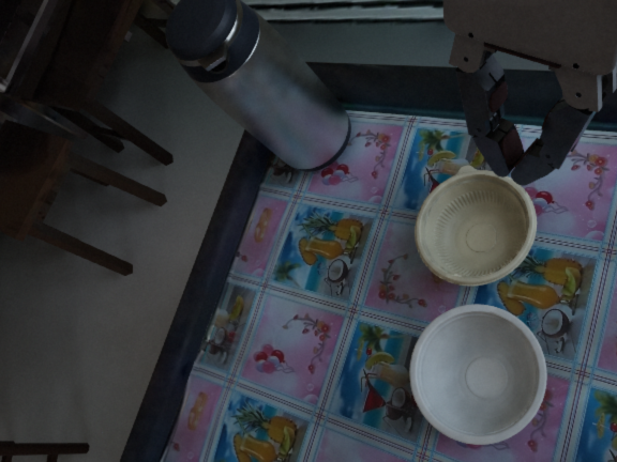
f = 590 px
Q1. Check which of the large steel vacuum flask at x=310, y=112 and the white bowl at x=481, y=394 is farther from the camera.
A1. large steel vacuum flask

Q2. Check which of the cream bowl at x=460, y=211 and point x=361, y=132 is farther from the camera.
A2. point x=361, y=132

Q3. Check which of point x=469, y=451 and point x=473, y=96 is farther from the camera.
A3. point x=469, y=451

Q4. Check which of point x=415, y=313 and point x=42, y=71 is farther from the camera.
A4. point x=42, y=71

